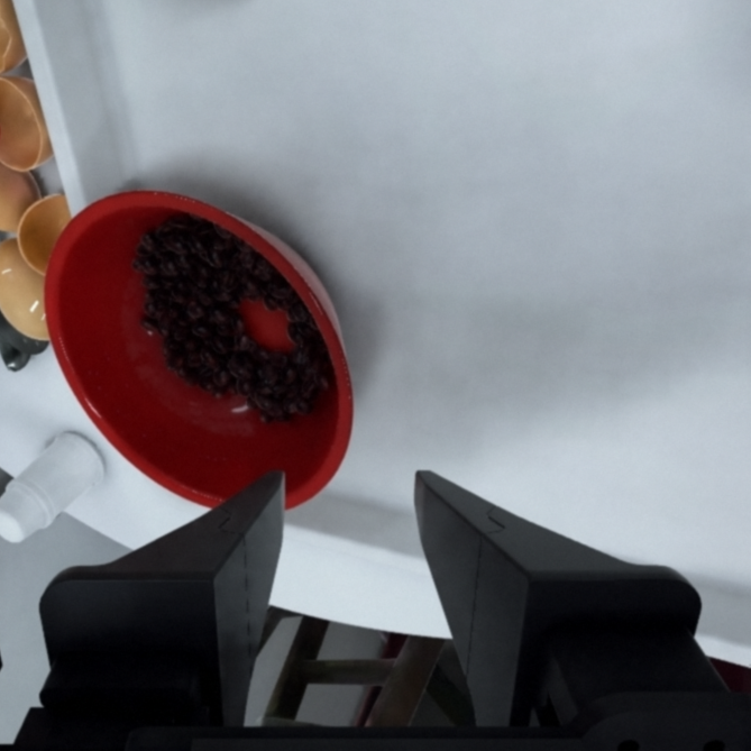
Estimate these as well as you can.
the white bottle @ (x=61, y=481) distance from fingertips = 314 mm
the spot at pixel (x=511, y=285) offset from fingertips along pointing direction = 104 mm
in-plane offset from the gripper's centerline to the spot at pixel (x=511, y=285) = right: 72 mm, up: 25 mm
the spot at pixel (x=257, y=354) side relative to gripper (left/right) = left
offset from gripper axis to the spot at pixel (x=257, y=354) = left: 40 mm, down: 26 mm
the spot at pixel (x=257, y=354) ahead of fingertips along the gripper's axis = 151 mm
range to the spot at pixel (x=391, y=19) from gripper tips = 171 mm
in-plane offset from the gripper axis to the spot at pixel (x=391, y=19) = right: 19 mm, up: 127 mm
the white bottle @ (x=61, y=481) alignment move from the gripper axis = left: 181 mm, down: 144 mm
